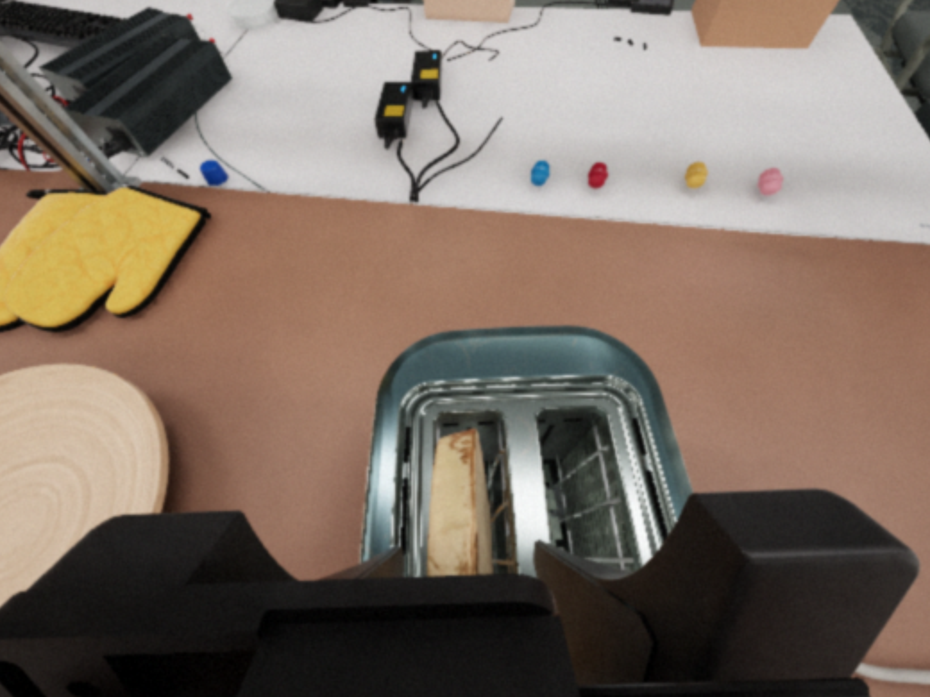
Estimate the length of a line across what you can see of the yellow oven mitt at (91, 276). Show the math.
Physical span ≈ 22.0 cm
Endpoints: (39, 329), (170, 198)
Apparent span = √((170 − 39)² + (329 − 198)²) = 185 px
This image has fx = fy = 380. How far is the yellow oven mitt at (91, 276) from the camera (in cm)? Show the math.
Distance from the camera = focal length × physical span ÷ apparent span = 380 × 22.0 ÷ 185 = 45.2 cm
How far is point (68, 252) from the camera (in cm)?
46.5
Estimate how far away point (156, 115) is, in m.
0.613
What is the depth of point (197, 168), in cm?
60.3
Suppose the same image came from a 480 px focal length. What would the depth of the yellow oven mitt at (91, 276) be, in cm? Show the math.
Distance from the camera = focal length × physical span ÷ apparent span = 480 × 22.0 ÷ 185 = 57.1 cm
